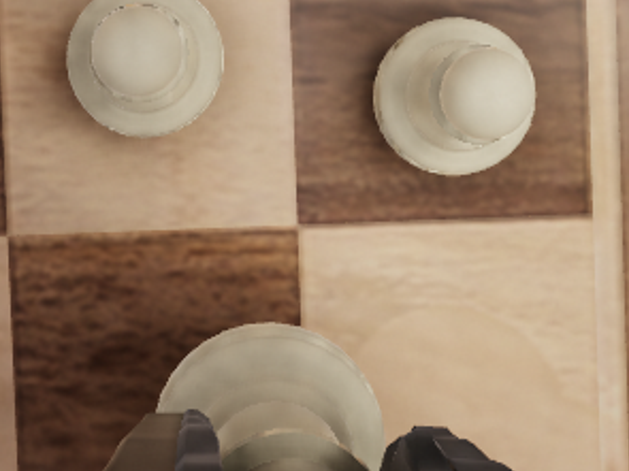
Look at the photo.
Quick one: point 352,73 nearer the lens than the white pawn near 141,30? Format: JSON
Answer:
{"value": false}
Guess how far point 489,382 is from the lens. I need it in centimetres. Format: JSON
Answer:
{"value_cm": 16.3}
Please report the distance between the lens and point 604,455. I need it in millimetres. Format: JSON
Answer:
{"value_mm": 165}
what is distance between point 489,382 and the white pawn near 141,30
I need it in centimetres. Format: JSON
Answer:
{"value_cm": 5.5}
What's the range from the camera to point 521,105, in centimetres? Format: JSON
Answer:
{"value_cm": 13.7}
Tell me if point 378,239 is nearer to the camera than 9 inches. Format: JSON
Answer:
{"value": true}
